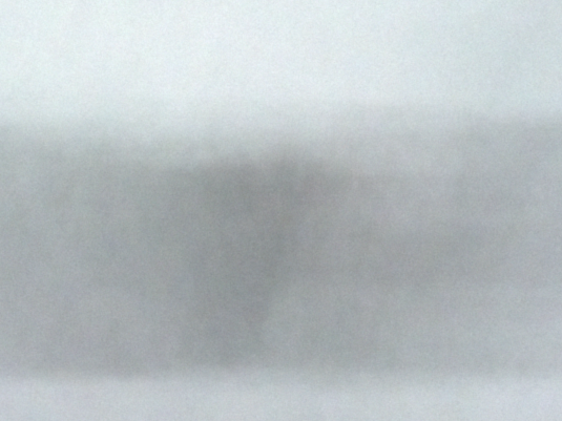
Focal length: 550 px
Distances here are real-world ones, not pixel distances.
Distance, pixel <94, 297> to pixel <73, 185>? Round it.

0.03 m

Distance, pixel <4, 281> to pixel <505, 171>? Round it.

0.11 m

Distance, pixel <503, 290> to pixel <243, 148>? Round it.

0.07 m

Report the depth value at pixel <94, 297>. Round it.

0.12 m

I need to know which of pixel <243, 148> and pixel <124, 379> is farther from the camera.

pixel <124, 379>

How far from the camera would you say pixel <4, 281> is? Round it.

0.12 m

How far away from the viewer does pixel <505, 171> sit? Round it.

0.12 m

